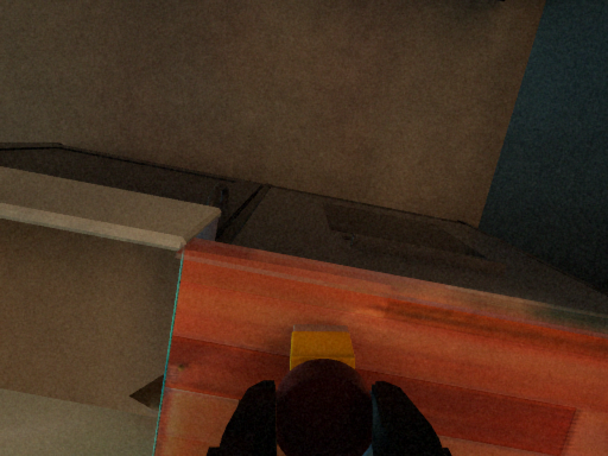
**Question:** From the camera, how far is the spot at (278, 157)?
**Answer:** The depth is 75.7 centimeters.

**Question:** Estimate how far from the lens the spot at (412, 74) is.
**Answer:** Estimated at 73.2 centimeters.

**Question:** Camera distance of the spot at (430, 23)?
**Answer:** I'd say 71.7 centimeters.

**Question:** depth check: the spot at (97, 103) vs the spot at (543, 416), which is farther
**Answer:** Probably the spot at (97, 103).

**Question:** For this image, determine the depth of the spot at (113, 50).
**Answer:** About 72.5 centimeters.

